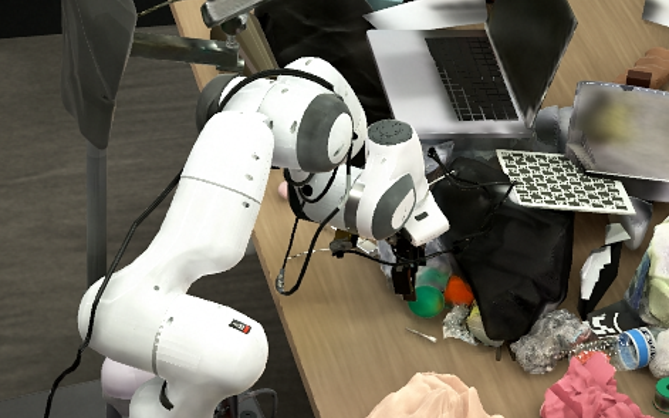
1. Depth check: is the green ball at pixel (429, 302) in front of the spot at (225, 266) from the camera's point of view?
no
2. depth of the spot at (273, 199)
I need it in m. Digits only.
3.77
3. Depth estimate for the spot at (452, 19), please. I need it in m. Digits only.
4.09
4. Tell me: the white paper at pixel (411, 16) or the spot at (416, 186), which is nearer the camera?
spot at (416, 186)
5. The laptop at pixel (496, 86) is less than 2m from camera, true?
no
